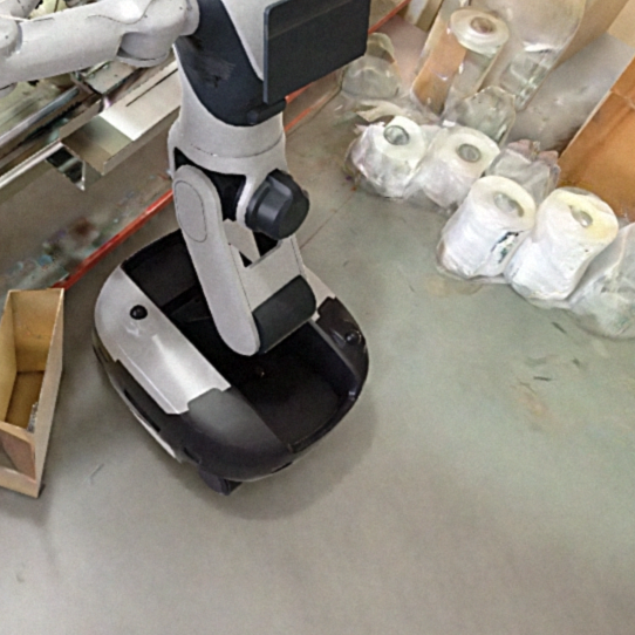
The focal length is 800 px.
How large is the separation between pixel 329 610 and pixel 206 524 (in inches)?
15.51

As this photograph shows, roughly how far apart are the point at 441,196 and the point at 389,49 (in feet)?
2.384

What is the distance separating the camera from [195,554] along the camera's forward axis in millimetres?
2133

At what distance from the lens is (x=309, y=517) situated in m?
2.281

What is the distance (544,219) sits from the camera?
268.4 centimetres

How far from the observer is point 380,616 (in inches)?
86.43

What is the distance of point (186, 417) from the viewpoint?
1.971m

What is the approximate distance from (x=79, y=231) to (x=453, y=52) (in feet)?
5.080

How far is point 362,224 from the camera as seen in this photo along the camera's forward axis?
9.526ft

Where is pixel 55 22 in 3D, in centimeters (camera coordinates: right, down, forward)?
(-40.0, -45.3, 118.1)

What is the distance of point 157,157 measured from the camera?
258.5 centimetres

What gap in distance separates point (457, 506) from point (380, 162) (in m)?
1.216

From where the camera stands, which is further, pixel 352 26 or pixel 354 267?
pixel 354 267

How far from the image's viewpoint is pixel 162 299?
224.8 cm

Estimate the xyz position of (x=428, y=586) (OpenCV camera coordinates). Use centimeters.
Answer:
(29.7, 73.7, 227.8)

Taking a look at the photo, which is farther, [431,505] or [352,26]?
[431,505]

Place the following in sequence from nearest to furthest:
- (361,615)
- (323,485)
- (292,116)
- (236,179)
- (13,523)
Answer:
(236,179), (13,523), (361,615), (323,485), (292,116)
